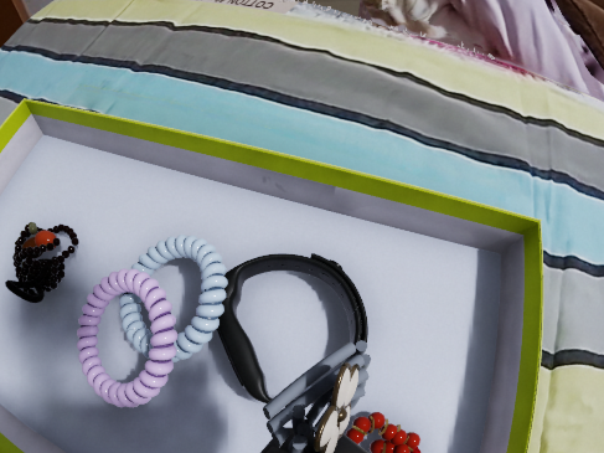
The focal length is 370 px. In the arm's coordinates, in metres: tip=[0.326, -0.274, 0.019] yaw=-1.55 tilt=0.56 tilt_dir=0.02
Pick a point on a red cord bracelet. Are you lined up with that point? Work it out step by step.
Red cord bracelet: at (388, 432)
Where the gripper would land: (300, 430)
Error right in the image ≈ 0.032 m
Error up in the image ≈ -0.002 m
Image right, in the arm's axes = (cos(yaw), sin(yaw)) = (cos(-1.55), sin(-1.55)) = (0.021, -1.000)
Image up, in the arm's axes = (-sin(yaw), cos(yaw)) = (1.000, 0.021)
Move = error right * image right + error up * image up = 0.032 * (0.021, -1.000) + (-0.002) * (1.000, 0.021) = (-0.001, -0.032) m
Goal = tip + move = (0.326, -0.274) + (-0.001, -0.032) = (0.325, -0.306) m
Length of the move = sqrt((-0.001)^2 + (-0.032)^2) = 0.032 m
Lined up (within 0.02 m)? 0.032 >= 0.02, so no
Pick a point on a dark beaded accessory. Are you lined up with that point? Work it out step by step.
Dark beaded accessory: at (48, 279)
Where the gripper would land: (300, 430)
Error right in the image ≈ -0.113 m
Error up in the image ≈ 0.052 m
Image right, in the arm's axes = (cos(yaw), sin(yaw)) = (cos(-1.55), sin(-1.55)) = (0.021, -1.000)
Image up, in the arm's axes = (-sin(yaw), cos(yaw)) = (1.000, 0.021)
Move = error right * image right + error up * image up = -0.113 * (0.021, -1.000) + 0.052 * (1.000, 0.021) = (0.050, 0.114) m
Goal = tip + move = (0.326, -0.274) + (0.050, 0.114) = (0.376, -0.160) m
Length of the move = sqrt(0.050^2 + 0.114^2) = 0.124 m
Lined up (within 0.02 m)? 0.124 >= 0.02, so no
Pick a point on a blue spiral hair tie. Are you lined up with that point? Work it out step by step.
Blue spiral hair tie: at (189, 247)
Where the gripper would land: (300, 430)
Error right in the image ≈ -0.044 m
Error up in the image ≈ 0.068 m
Image right, in the arm's axes = (cos(yaw), sin(yaw)) = (cos(-1.55), sin(-1.55)) = (0.021, -1.000)
Image up, in the arm's axes = (-sin(yaw), cos(yaw)) = (1.000, 0.021)
Move = error right * image right + error up * image up = -0.044 * (0.021, -1.000) + 0.068 * (1.000, 0.021) = (0.067, 0.045) m
Goal = tip + move = (0.326, -0.274) + (0.067, 0.045) = (0.393, -0.229) m
Length of the move = sqrt(0.067^2 + 0.045^2) = 0.081 m
Lined up (within 0.02 m)? 0.081 >= 0.02, so no
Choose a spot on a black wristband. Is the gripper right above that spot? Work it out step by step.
Black wristband: at (254, 385)
Where the gripper would land: (300, 430)
Error right in the image ≈ -0.016 m
Error up in the image ≈ 0.017 m
Image right, in the arm's axes = (cos(yaw), sin(yaw)) = (cos(-1.55), sin(-1.55)) = (0.021, -1.000)
Image up, in the arm's axes = (-sin(yaw), cos(yaw)) = (1.000, 0.021)
Move = error right * image right + error up * image up = -0.016 * (0.021, -1.000) + 0.017 * (1.000, 0.021) = (0.017, 0.016) m
Goal = tip + move = (0.326, -0.274) + (0.017, 0.016) = (0.343, -0.258) m
Length of the move = sqrt(0.017^2 + 0.016^2) = 0.023 m
Lined up (within 0.02 m)? 0.023 >= 0.02, so no
